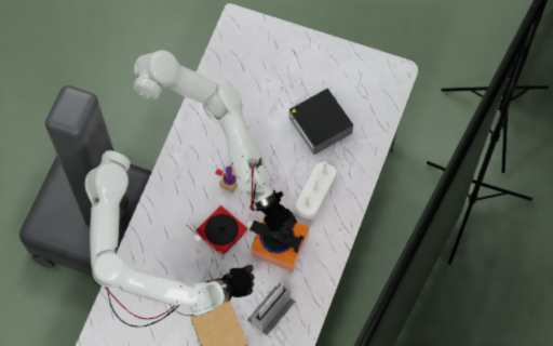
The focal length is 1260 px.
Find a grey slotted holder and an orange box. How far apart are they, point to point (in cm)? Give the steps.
Grey slotted holder: at (273, 317), depth: about 444.7 cm
Orange box: at (260, 229), depth: about 449.4 cm
Offset in the image plane: about 31.0 cm
Depth offset = 449.4 - 444.7 = 4.7 cm
Distance = sqrt(offset in the image plane^2 + depth offset^2) = sqrt(31.0^2 + 4.7^2) = 31.4 cm
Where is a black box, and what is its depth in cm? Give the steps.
Position in the image: (327, 116)
Edge pixels: (306, 99), (335, 142)
Size in the image = sqrt((335 - 306)^2 + (142 - 99)^2) = 52 px
Real size: about 19.3 cm
Distance from the camera = focal length * real size / size in the image = 1260 * 19.3 / 52 = 467.7 cm
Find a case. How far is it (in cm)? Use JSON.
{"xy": [216, 229], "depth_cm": 458.6}
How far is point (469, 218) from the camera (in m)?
5.380
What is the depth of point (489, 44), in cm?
571.0
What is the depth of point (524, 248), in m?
5.326
